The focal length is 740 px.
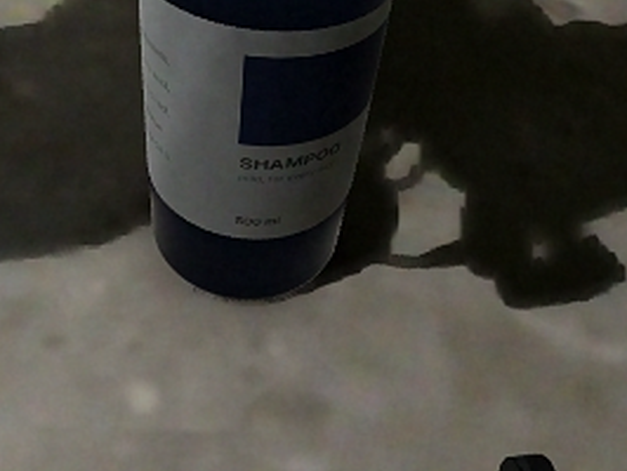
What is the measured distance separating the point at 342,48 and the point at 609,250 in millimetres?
177

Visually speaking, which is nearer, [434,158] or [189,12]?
[189,12]

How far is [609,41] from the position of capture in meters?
0.40

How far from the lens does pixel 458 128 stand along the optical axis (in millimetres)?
335

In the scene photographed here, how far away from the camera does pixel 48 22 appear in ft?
1.15

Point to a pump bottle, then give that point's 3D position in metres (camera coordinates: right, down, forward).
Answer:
(253,140), at (-0.016, -0.026, 0.197)

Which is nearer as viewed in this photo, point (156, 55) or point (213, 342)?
point (156, 55)

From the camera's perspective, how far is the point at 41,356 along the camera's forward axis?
9.32 inches

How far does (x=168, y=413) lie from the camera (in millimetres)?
232

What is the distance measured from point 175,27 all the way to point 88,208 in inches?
4.88

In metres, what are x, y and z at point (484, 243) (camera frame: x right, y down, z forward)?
(0.069, 0.004, 0.294)

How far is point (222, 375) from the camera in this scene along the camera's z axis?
24.3cm

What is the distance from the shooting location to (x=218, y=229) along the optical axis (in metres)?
0.23

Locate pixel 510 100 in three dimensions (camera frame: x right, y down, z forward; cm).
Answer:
(9.9, -6.5, 35.4)

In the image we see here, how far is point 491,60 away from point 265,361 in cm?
21.3

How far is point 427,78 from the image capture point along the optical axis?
1.166 feet

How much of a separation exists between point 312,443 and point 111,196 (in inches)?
4.99

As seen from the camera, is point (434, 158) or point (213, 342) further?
point (434, 158)
